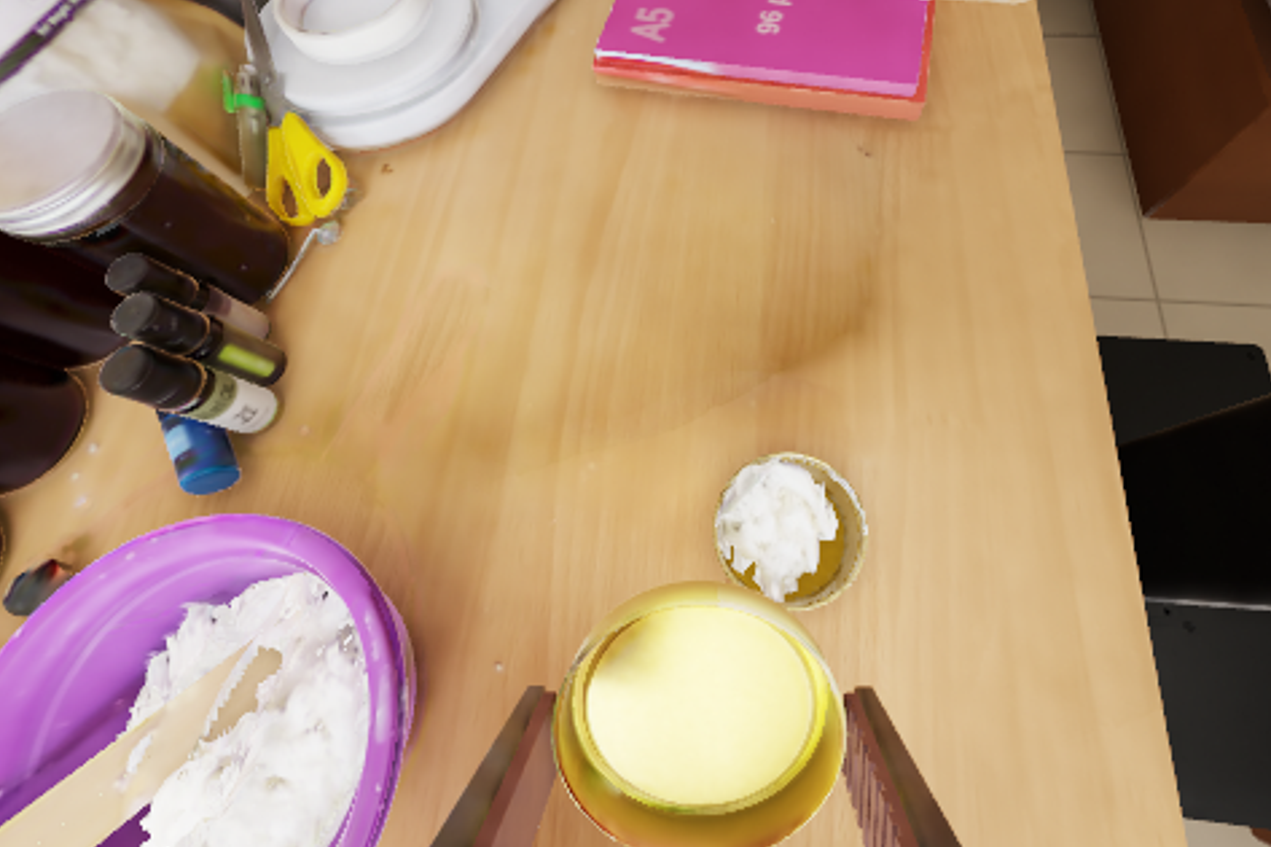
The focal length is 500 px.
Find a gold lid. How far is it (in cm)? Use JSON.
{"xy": [640, 743], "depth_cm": 12.0}
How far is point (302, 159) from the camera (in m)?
0.304
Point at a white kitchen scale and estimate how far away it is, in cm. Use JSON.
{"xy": [366, 108], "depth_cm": 30.7}
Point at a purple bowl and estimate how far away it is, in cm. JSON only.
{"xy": [90, 689], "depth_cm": 19.3}
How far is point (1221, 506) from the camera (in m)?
0.366
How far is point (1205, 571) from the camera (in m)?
0.375
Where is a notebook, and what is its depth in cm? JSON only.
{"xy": [694, 82], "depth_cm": 32.2}
